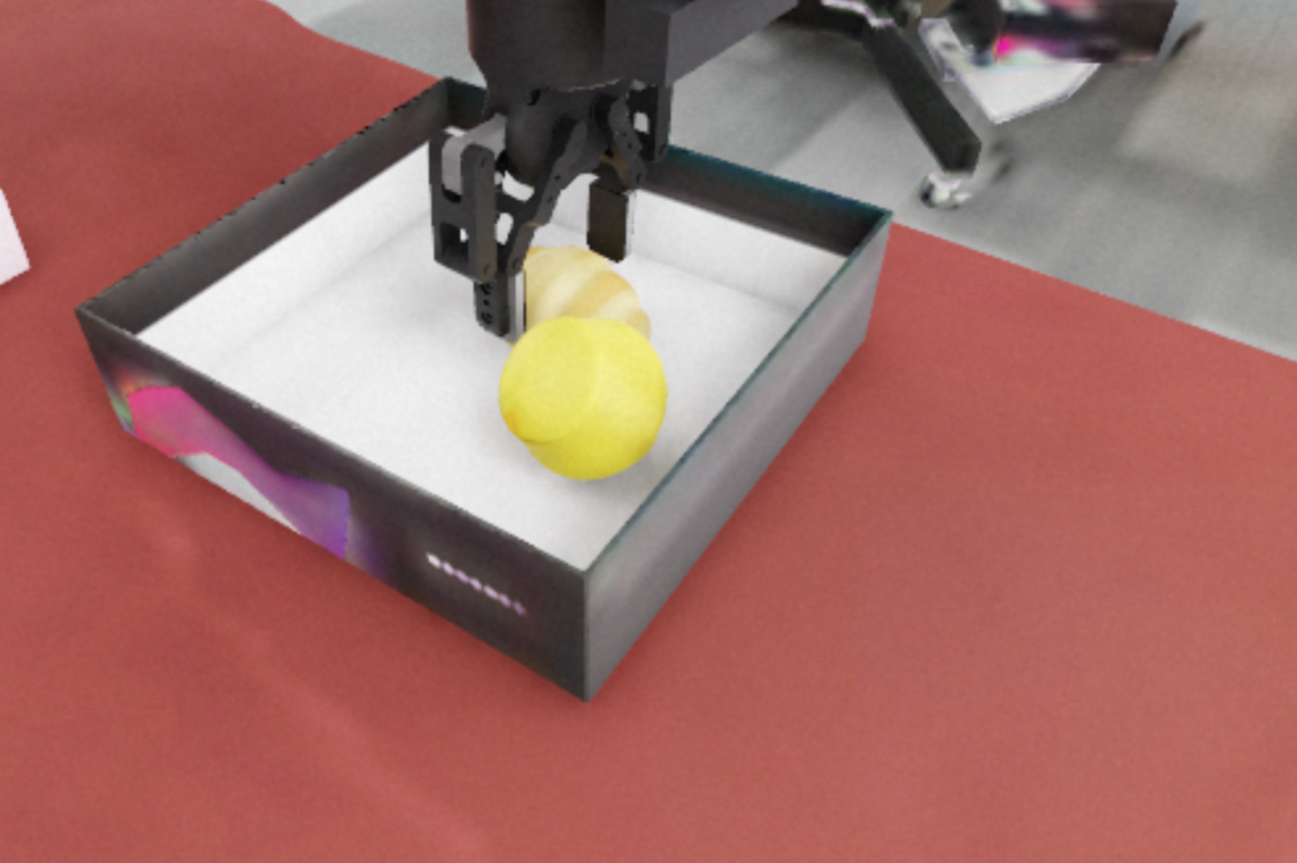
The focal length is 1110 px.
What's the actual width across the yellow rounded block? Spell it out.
sixty-nine millimetres
